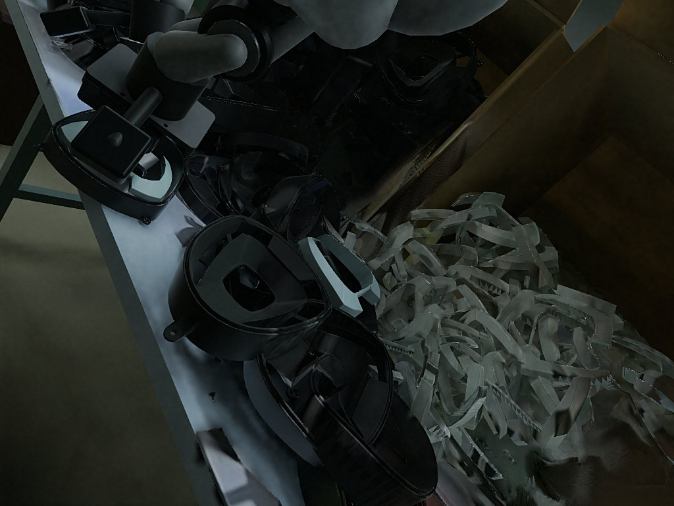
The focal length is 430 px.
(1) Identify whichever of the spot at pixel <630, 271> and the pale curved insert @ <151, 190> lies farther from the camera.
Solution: The spot at pixel <630, 271>.
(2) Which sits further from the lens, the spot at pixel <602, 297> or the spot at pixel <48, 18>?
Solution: The spot at pixel <602, 297> lies farther out.
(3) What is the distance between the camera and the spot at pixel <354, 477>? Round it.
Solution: Its depth is about 33 centimeters.
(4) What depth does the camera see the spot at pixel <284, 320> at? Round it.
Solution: The depth is 38 centimeters.
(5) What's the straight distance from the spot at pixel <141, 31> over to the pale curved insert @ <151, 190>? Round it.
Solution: Around 18 centimeters.
